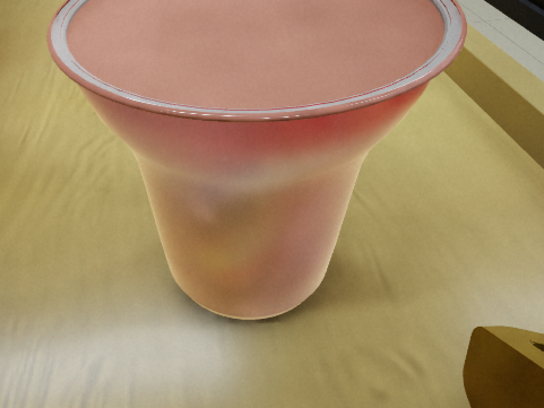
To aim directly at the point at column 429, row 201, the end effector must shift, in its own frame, down.
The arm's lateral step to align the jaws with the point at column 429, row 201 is 0.08 m to the right.
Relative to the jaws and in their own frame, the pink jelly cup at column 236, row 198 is 0.01 m to the right, 0.02 m up and 0.03 m forward.
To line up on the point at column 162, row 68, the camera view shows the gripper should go up.
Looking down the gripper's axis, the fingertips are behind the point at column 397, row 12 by 0.05 m.
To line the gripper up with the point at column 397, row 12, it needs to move 0.05 m to the right.
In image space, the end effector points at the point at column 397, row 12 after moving up.
